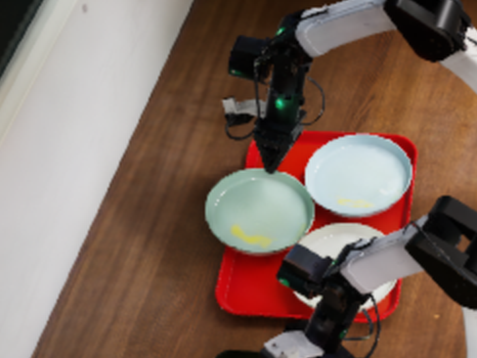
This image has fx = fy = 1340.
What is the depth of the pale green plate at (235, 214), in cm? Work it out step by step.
Real span ≈ 18.5 cm
Edge pixels: (205, 212), (314, 212)
Apparent span = 314 − 205 = 109 px
Depth = focal length × real span ÷ apparent span = 1340 × 18.5 ÷ 109 = 227.4 cm
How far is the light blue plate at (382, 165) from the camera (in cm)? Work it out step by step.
Real span ≈ 18.2 cm
Edge pixels: (304, 176), (410, 176)
Apparent span = 410 − 304 = 106 px
Depth = focal length × real span ÷ apparent span = 1340 × 18.2 ÷ 106 = 230.1 cm
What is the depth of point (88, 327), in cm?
218.8
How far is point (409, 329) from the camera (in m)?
2.119
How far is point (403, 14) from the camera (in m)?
1.985
